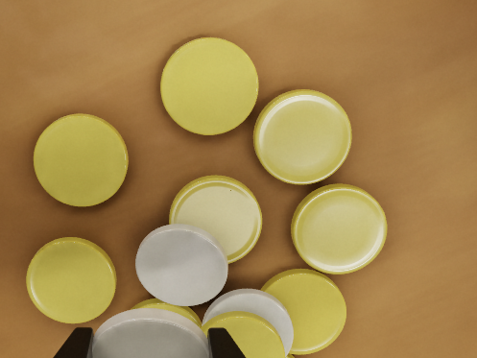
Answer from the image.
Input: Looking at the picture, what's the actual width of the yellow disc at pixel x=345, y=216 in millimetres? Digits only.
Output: 28
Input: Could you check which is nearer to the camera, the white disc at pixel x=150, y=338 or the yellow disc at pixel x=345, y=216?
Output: white disc
